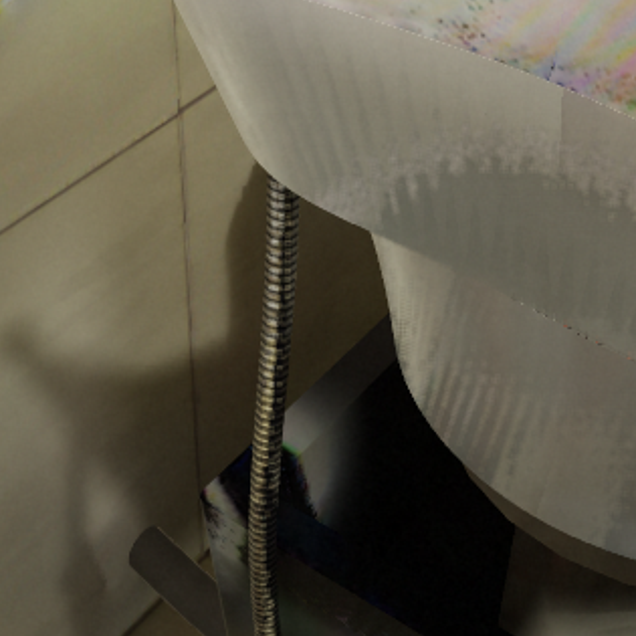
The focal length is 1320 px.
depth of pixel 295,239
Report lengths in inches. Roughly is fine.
It's 19 in away.
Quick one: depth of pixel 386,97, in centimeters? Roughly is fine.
I'd say 37 cm.
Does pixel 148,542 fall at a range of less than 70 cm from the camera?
nope
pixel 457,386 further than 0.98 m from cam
nope
